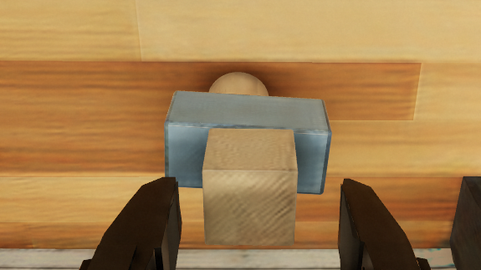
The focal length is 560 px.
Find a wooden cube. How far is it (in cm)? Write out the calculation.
Location: (244, 161)
Edge pixels: (250, 128), (250, 244)
Size in pixels = 244 - 128 = 116 px
Physical size ≈ 4.0 cm
Depth = focal length × physical size / size in pixels = 560 × 4.0 / 116 = 19.3 cm
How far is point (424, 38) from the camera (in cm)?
24.4
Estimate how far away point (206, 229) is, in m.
0.183
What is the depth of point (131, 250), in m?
0.147
